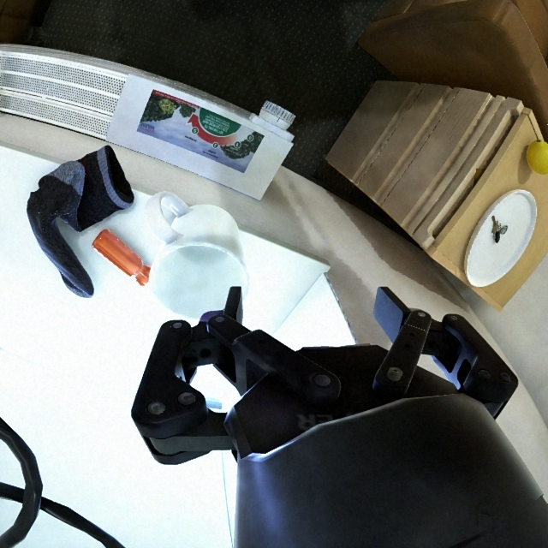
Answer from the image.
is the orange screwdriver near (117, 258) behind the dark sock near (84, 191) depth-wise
Yes.
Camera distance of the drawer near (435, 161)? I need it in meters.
0.471 meters.
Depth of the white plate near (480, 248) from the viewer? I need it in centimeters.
46.3 centimeters.
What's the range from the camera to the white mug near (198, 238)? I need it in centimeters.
21.0 centimeters.
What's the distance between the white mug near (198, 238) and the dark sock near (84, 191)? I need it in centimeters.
16.6 centimeters.
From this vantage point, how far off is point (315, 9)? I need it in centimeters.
62.1 centimeters.
